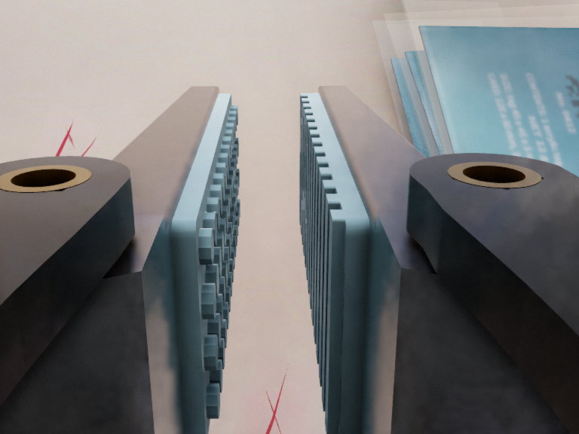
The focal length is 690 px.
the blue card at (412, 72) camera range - 179 mm
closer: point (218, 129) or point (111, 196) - Point (111, 196)
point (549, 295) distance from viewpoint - 29 mm
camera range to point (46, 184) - 47 mm
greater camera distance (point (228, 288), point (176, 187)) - Point (228, 288)
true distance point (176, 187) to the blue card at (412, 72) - 130 mm
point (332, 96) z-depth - 102 mm
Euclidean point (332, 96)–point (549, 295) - 76 mm
